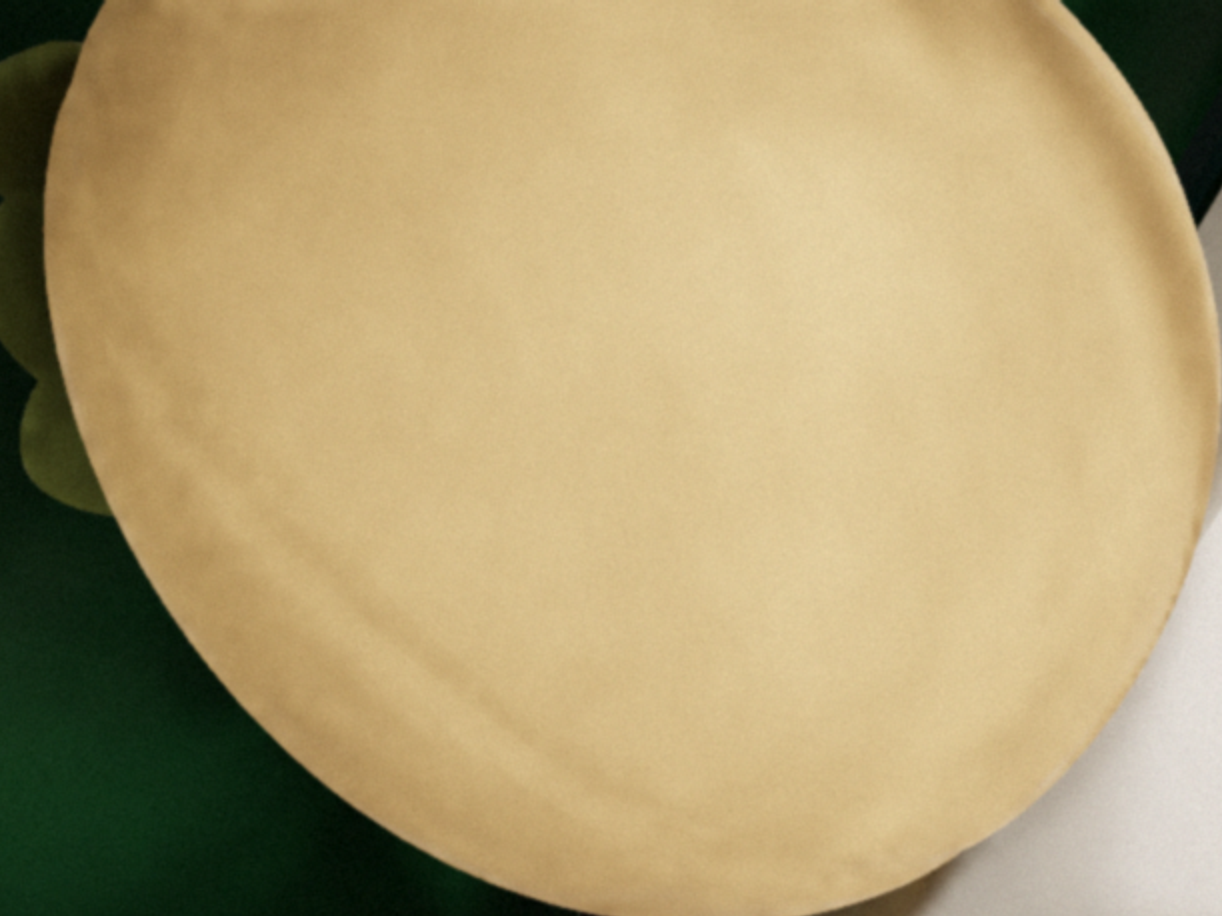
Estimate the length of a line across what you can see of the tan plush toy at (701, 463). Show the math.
Physical span ~ 9.6 cm
Endpoints: (22, 463), (1215, 463)
Span in the image = 1215 - 22 = 1193 px
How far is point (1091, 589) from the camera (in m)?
0.07
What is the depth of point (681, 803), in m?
0.07
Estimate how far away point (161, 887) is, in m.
0.14
